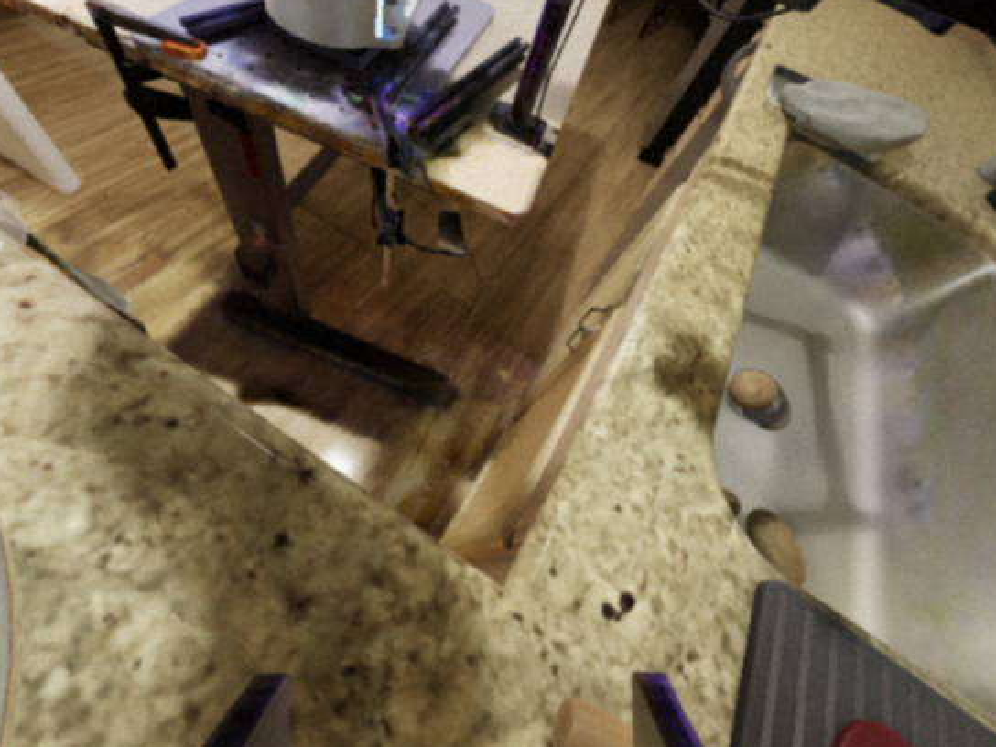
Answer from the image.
how far do I still have to push forward to be even with the drying mat at (790,703)
Use m. -> ~0.143 m.
sideways move needed to align with pixel (37,674)? Use m. -> 0.191 m to the left.
How far does the hand have to reach forward to get level with pixel (37,674)? Use m. -> ~0.078 m.
